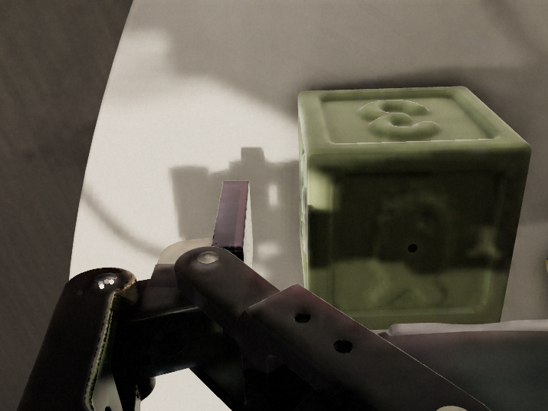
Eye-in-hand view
Could you tell me how far to the left or right the point at (547,285) is from the fingers?
Answer:
Right by 3 inches.
Tell me whether the point at (520,230) sits left of the fingers. Reply YES or NO.
Answer:
NO.
What is the projected distance from the fingertips to the point at (520,230) along the approach direction?
Answer:
1 inch.
How far the fingers are from the point at (187,21)?
Answer:
3 inches.
How far back from the lens is the point at (547,285)?
Answer:
9 inches.
